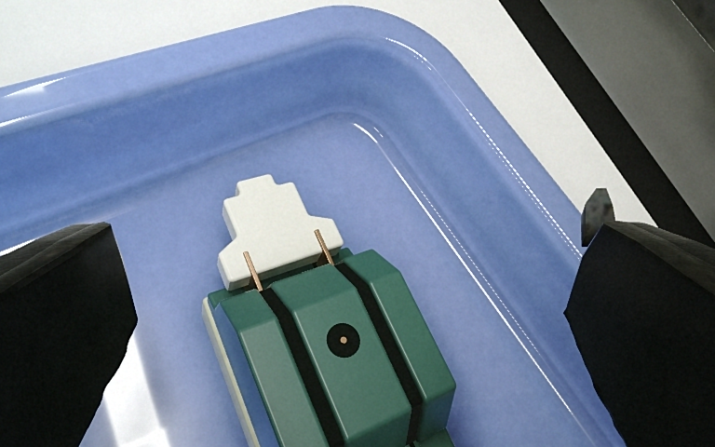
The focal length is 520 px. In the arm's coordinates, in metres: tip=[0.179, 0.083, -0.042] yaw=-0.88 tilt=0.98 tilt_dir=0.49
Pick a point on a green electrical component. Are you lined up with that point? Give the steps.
Green electrical component: pixel (330, 372)
Where the gripper would land, going straight down: (325, 314)
Gap right in the image ≈ 0.001 m
Gap up in the image ≈ -0.013 m
Image right, in the arm's axes = (cos(yaw), sin(yaw)) = (cos(-0.88), sin(-0.88)) = (0.637, -0.771)
Image up, in the arm's axes = (-sin(yaw), cos(yaw)) = (0.771, 0.637)
Move = gap right * image right + gap up * image up = 0.001 * (0.637, -0.771) + (-0.013) * (0.771, 0.637) = (-0.009, -0.009) m
Target = tip + move = (0.179, 0.083) + (-0.009, -0.009) = (0.170, 0.074) m
Distance to move = sqrt((-0.009)^2 + (-0.009)^2) = 0.013 m
Lined up (within 0.02 m)? 0.013 < 0.02, so yes
